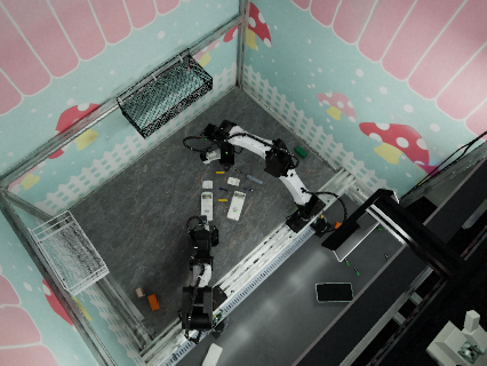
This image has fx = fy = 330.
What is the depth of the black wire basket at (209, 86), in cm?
138.2
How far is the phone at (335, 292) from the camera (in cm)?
136.3
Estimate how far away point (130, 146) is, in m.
1.623
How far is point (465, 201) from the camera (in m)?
0.586
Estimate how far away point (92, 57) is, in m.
1.118
